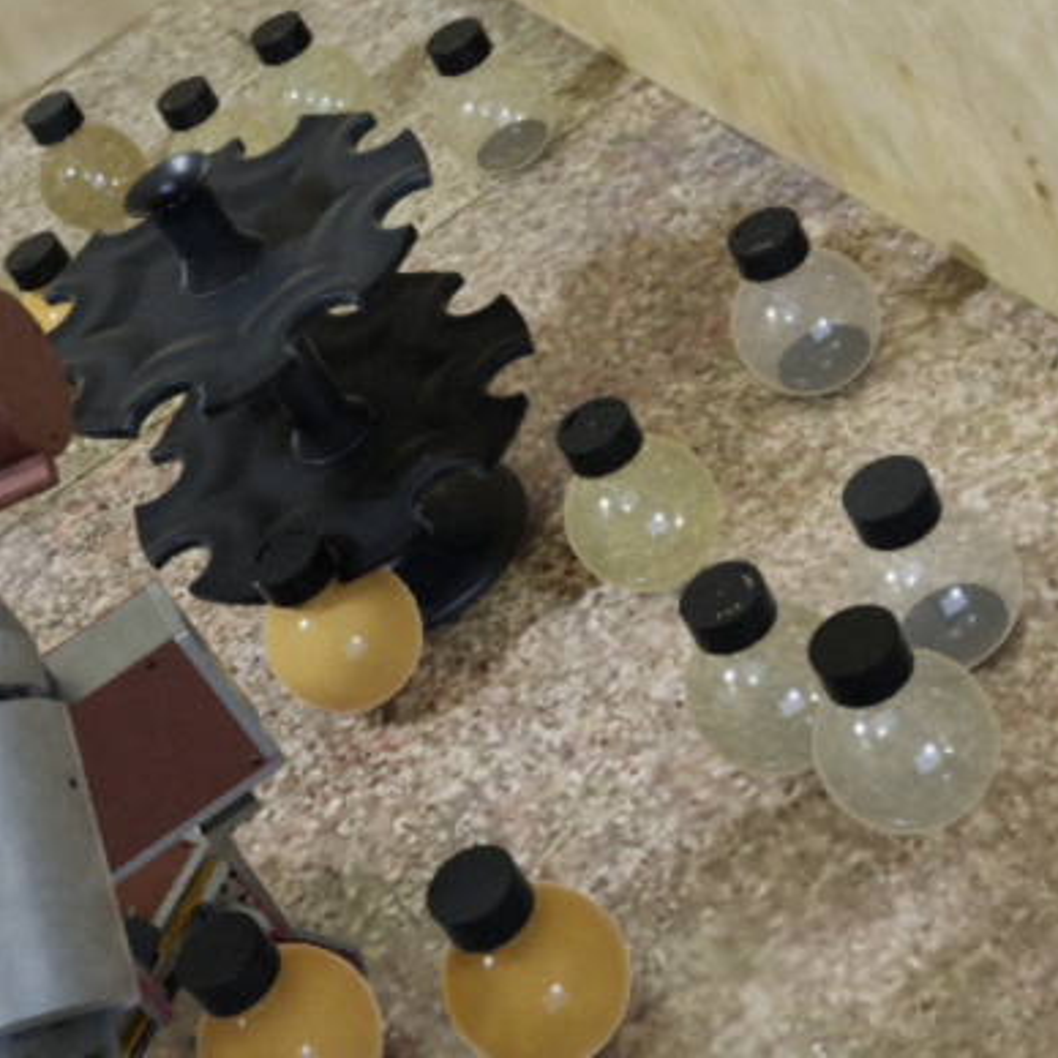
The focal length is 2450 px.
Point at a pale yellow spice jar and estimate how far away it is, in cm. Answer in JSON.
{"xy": [647, 519], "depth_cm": 122.7}
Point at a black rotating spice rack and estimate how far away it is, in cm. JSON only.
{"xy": [214, 284], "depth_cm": 124.4}
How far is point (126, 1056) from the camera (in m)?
1.096
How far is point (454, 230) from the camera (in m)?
1.634
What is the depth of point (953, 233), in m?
1.361
